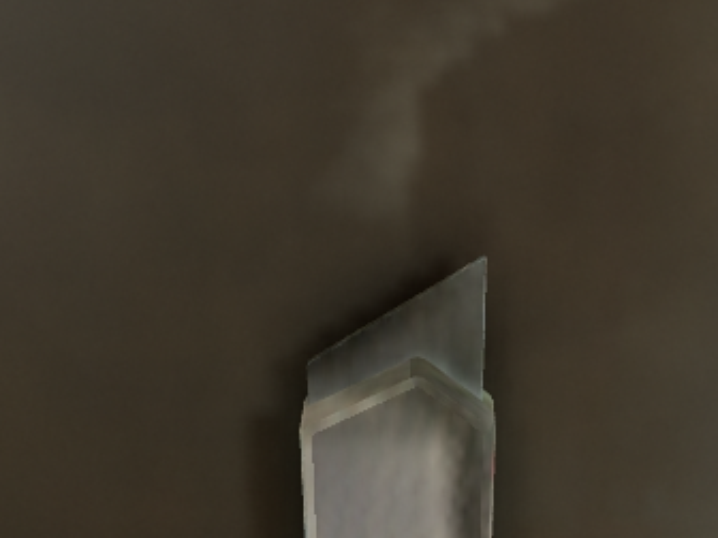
The depth at the silver utility knife seen at (389, 489) is 126 mm.
Pixel (306, 453) has a depth from the camera of 125 mm.
A straight line from pixel (325, 466) to the silver utility knife seen at (389, 489) would be 7 mm long.
In the real scene, pixel (306, 453) and pixel (445, 517) are separated by 15 mm, point to point.
Judging by eye, pixel (445, 517) is 128 mm from the camera.
The camera is separated from pixel (370, 449) by 125 mm.
The distance from the camera to pixel (377, 496) is 127 mm.
The distance from the camera to pixel (375, 406) is 123 mm.
